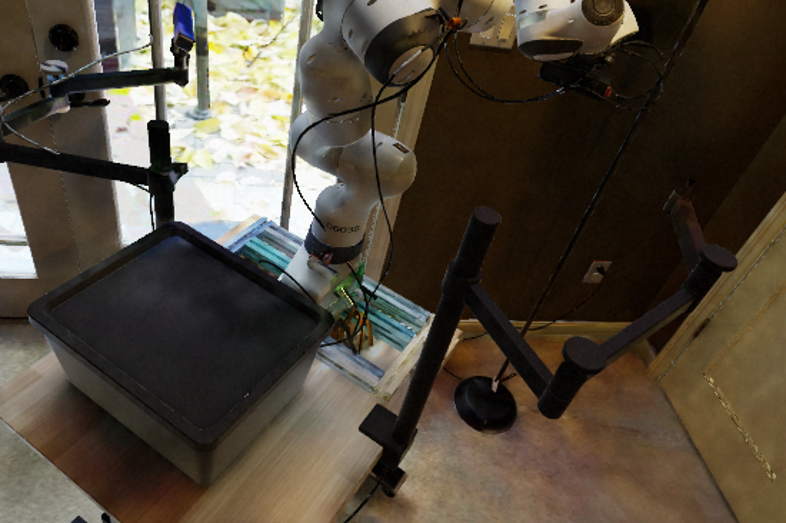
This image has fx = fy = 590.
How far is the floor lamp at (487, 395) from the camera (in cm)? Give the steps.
True span ≈ 20.7 cm
Opposite edges: (479, 376), (504, 431)
Span in the image = √((504 − 479)² + (431 − 376)²) = 60 px
Distance from the camera = focal length × true span / span in the image = 590 × 20.7 / 60 = 203.6 cm
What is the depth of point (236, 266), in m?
1.124
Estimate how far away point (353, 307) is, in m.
1.217
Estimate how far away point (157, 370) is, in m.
0.935
